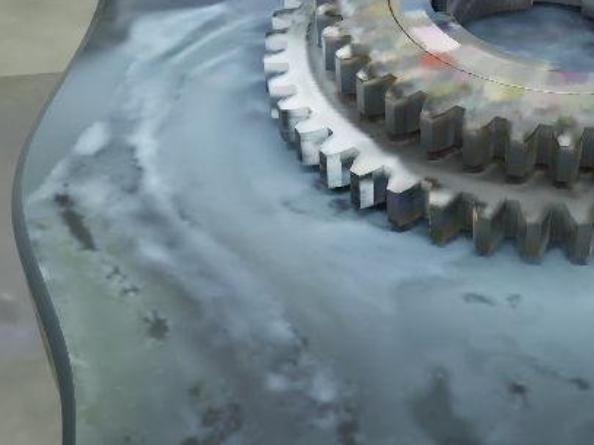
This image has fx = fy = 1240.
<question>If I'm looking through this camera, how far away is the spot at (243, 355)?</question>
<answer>193mm</answer>
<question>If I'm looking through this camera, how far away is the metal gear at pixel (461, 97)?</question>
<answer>206mm</answer>
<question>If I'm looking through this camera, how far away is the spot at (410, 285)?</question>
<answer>202mm</answer>
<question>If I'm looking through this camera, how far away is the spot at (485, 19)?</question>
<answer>259mm</answer>
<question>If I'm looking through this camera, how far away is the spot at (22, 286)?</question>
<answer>1221mm</answer>
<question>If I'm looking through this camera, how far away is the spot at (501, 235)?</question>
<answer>205mm</answer>
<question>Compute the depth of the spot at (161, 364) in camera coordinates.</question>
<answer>192mm</answer>
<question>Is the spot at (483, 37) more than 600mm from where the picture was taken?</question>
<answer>no</answer>
